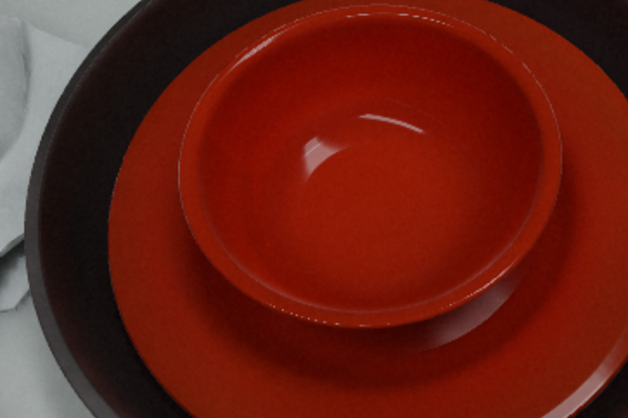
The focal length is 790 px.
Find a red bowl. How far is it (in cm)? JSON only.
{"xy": [345, 154], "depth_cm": 40.3}
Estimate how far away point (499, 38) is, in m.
0.42
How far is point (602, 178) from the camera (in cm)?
36.7
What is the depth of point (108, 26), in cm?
49.4
